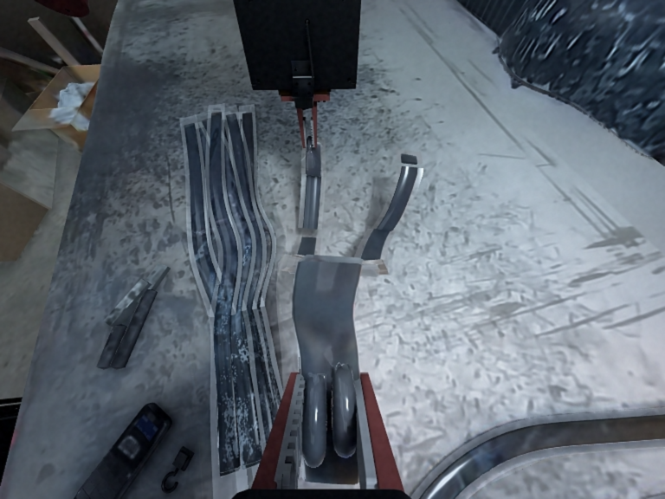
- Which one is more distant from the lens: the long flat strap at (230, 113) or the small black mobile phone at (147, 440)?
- The long flat strap
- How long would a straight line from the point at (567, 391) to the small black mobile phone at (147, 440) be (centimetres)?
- 56.9 centimeters
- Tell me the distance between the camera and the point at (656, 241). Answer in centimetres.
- 42.4 centimeters
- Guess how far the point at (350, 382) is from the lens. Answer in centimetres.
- 9.1 centimeters
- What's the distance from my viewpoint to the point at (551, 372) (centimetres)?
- 33.7 centimeters
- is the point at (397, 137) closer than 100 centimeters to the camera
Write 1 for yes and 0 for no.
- 1
